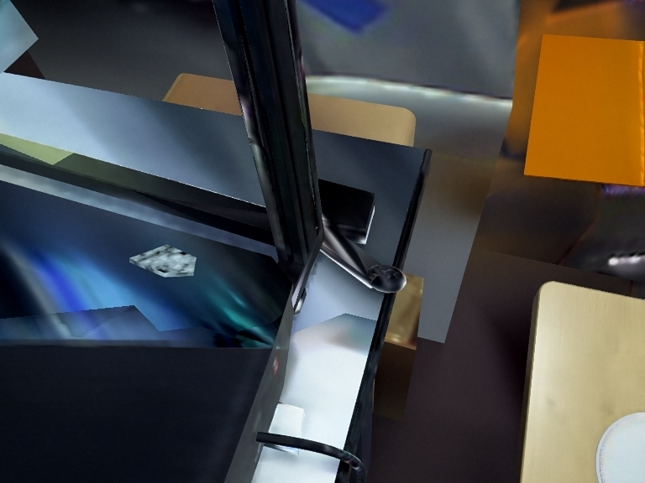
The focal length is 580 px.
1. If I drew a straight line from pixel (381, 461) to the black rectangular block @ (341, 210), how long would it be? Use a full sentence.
The 3D distance between pixel (381, 461) and the black rectangular block @ (341, 210) comes to 845 mm.
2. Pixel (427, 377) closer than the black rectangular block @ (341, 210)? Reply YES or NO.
NO
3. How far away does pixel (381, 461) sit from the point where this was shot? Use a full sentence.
In camera coordinates, pixel (381, 461) has a depth of 1150 mm.
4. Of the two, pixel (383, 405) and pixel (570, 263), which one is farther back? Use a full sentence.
Between pixel (383, 405) and pixel (570, 263), the object deeper in the scene is pixel (570, 263).
